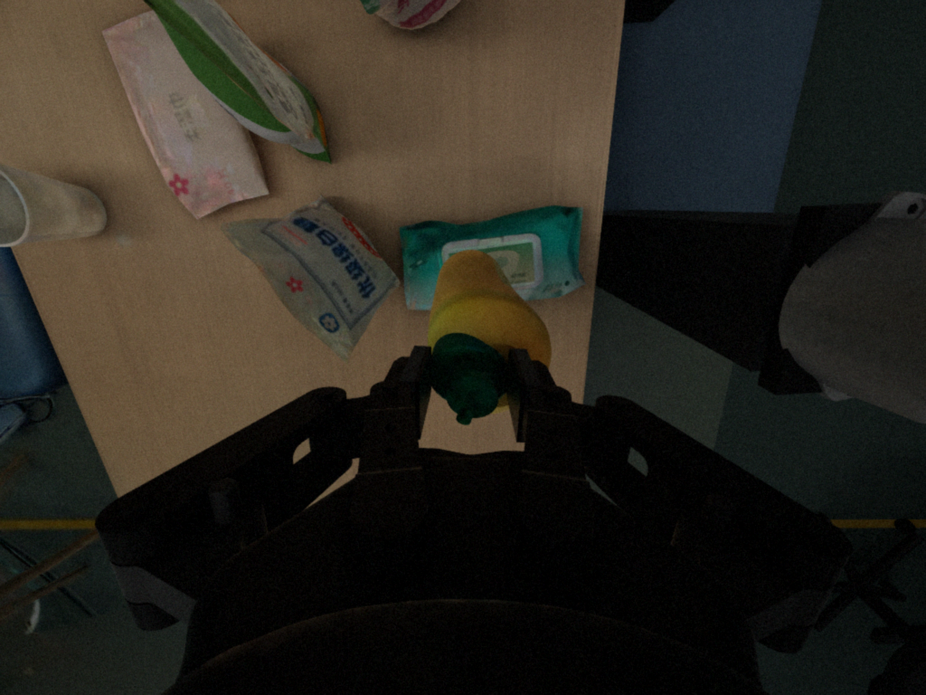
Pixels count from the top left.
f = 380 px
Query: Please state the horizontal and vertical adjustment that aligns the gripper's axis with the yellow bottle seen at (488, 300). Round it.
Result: right: 0 inches / up: 1 inch
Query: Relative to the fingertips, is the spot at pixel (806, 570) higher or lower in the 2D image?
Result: lower
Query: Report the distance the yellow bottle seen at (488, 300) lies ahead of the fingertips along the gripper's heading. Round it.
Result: roughly 1 inch
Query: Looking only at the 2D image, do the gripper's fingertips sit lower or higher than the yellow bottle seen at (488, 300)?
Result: lower
